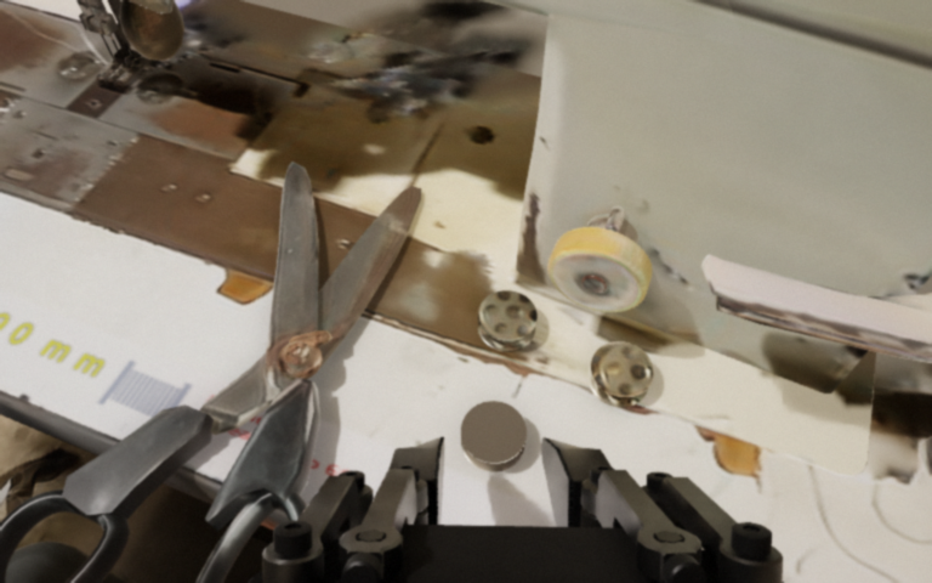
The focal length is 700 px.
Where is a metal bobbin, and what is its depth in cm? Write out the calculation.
Pixel: (504, 437)
Endpoints: (493, 400), (493, 472)
Size in the image = 472 - 400 = 72 px
Actual size ≈ 2.6 cm
Depth = focal length * actual size / size in the image = 700 * 2.6 / 72 = 25.3 cm
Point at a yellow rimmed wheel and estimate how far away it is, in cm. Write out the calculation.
Pixel: (621, 278)
Endpoints: (552, 250), (647, 288)
Size in the image = sqrt((647 - 552)^2 + (288 - 250)^2) = 102 px
Actual size ≈ 3.6 cm
Depth = focal length * actual size / size in the image = 700 * 3.6 / 102 = 24.7 cm
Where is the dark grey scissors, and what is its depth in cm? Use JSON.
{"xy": [125, 473], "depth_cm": 24.6}
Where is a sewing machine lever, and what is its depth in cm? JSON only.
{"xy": [911, 332], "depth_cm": 20.7}
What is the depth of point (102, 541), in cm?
23.4
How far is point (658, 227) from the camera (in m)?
0.250
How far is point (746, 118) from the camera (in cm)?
20.5
